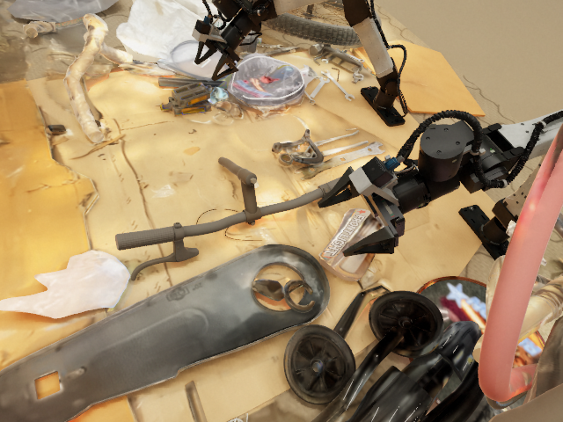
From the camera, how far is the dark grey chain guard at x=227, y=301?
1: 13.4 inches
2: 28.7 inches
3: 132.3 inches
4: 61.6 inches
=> 2
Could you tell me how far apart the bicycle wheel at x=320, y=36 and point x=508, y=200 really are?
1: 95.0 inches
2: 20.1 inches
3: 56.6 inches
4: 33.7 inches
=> 4
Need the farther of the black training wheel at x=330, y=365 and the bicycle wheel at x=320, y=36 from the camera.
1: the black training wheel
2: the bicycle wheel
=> 2
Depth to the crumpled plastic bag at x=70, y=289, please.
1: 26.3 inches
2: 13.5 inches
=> 1
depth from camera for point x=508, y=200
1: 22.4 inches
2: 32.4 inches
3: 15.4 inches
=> 2
